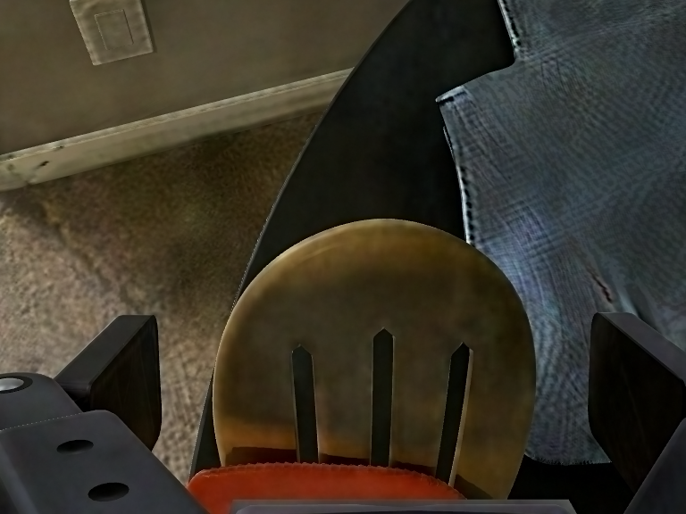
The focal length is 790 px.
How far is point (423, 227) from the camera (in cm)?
12.5
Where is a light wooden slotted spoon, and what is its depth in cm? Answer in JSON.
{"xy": [405, 292], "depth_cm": 12.6}
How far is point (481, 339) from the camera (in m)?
0.132
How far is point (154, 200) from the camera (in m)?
1.189
